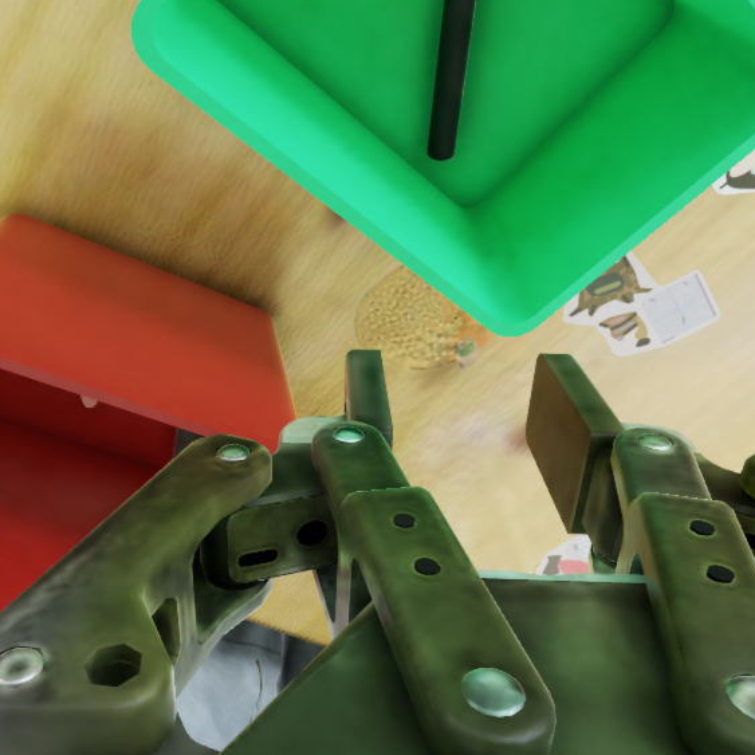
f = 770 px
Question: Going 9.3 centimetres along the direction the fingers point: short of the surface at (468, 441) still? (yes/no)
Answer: Yes.

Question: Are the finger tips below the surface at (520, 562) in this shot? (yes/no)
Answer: No.

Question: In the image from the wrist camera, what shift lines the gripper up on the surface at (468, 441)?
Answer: Right: 4.1 centimetres, down: 11.1 centimetres.

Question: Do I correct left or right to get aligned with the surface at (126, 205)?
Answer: Left.

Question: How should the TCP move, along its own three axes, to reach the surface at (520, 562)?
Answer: Right: 8.4 centimetres, down: 20.6 centimetres, forward: 19.9 centimetres.

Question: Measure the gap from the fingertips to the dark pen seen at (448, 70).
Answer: 12.8 centimetres.

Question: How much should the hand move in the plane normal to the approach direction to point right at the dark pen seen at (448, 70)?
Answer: Right: 1.0 centimetres, up: 5.8 centimetres.

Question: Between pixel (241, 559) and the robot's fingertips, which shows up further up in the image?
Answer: The robot's fingertips.

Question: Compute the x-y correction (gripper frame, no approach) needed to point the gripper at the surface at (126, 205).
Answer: Left: 10.3 centimetres, up: 1.1 centimetres.

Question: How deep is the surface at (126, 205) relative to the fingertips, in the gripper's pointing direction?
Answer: 13.1 centimetres.

